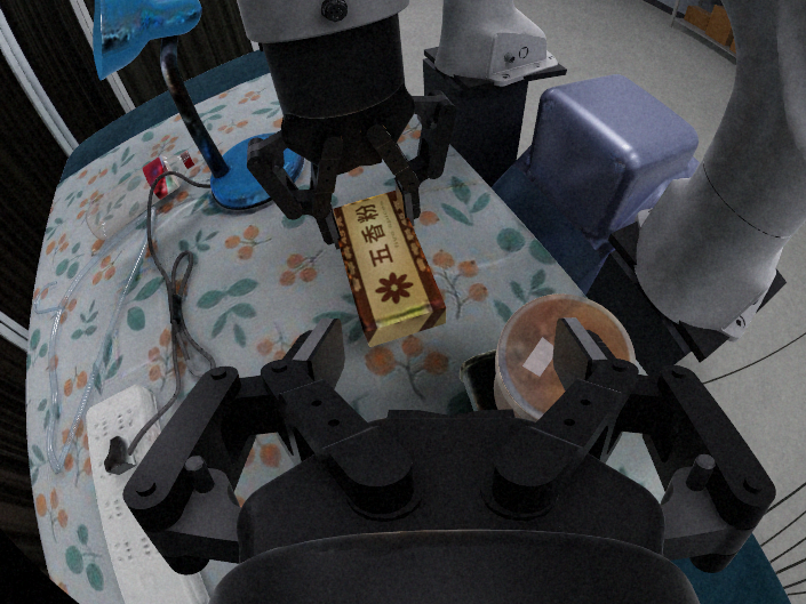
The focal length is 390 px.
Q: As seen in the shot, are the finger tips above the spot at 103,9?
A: No.
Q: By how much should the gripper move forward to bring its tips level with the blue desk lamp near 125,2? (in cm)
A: Projected onto the approach axis, the distance from the fingertips to the blue desk lamp near 125,2 comes to 13.6 centimeters.
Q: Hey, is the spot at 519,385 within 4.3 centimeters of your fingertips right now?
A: No.
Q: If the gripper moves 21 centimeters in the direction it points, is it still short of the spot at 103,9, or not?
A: No.
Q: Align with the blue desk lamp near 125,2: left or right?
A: Compared with the jaws, the blue desk lamp near 125,2 is off to the left.
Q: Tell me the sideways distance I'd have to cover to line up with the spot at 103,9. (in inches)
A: The left-right offset of the spot at 103,9 with respect to the end effector is 12.0 inches to the left.
